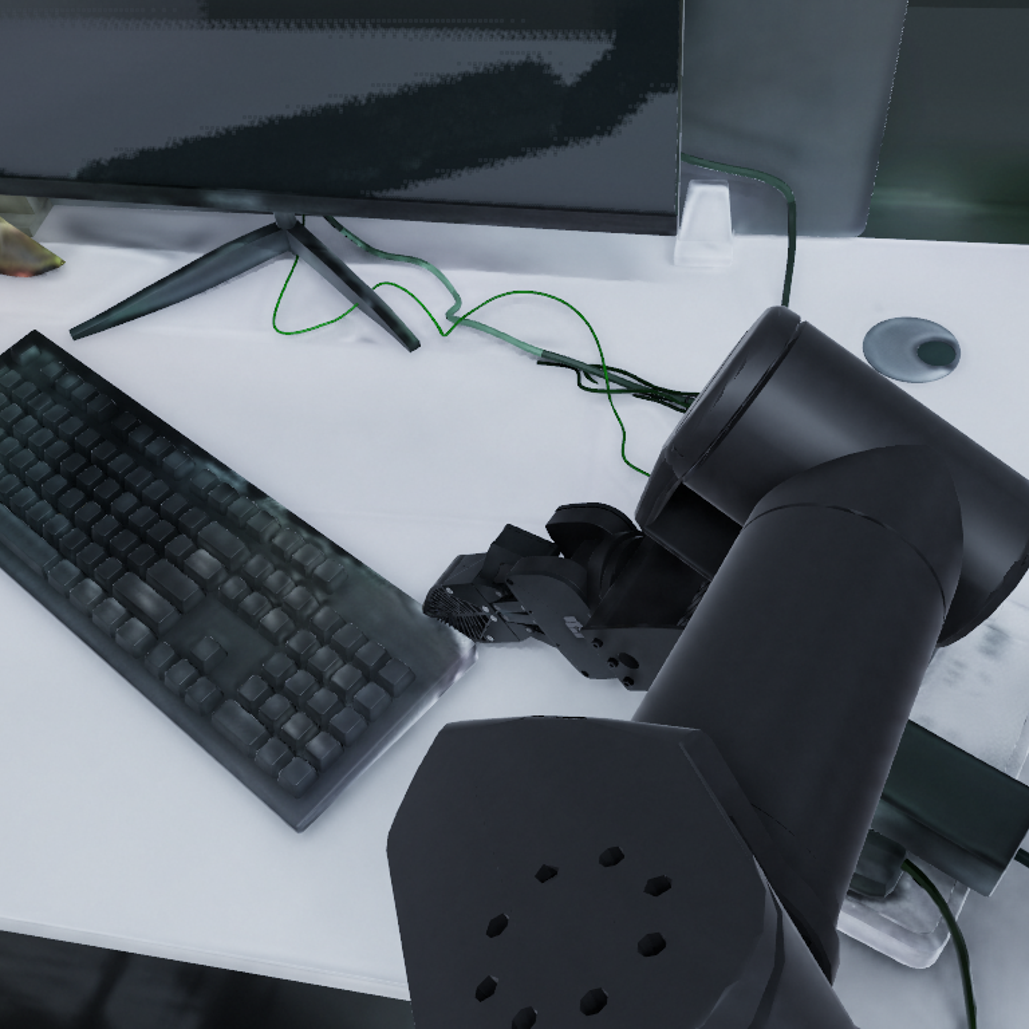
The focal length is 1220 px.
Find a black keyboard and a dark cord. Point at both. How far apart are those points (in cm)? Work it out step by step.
Black keyboard: pixel (70, 509), depth: about 80.5 cm
Dark cord: pixel (968, 994), depth: about 56.0 cm
Difference in the image plane: about 54.3 cm
Depth difference = 80.5 - 56.0 = 24.5 cm
Distance = sqrt(difference in the image plane^2 + depth difference^2) = sqrt(54.3^2 + 24.5^2) = 59.6 cm
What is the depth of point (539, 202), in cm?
80.8
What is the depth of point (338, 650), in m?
0.718
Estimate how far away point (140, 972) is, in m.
0.904
